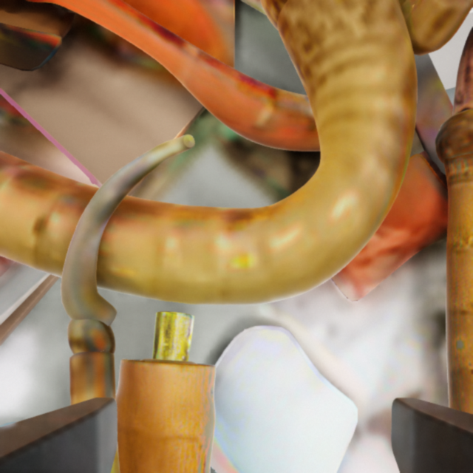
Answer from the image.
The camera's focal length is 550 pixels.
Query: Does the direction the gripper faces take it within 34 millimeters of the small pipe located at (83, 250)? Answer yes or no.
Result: no
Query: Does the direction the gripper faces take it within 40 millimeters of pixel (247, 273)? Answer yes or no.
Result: yes
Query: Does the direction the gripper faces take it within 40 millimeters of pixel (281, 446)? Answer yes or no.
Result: no
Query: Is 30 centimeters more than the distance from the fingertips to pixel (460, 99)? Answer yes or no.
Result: yes
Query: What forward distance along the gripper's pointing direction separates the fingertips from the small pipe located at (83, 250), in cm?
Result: 7.6 centimeters
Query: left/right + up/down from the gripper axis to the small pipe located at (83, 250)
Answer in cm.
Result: left by 5.5 centimeters, up by 2.8 centimeters
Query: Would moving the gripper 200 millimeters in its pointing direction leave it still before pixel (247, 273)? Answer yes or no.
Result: no
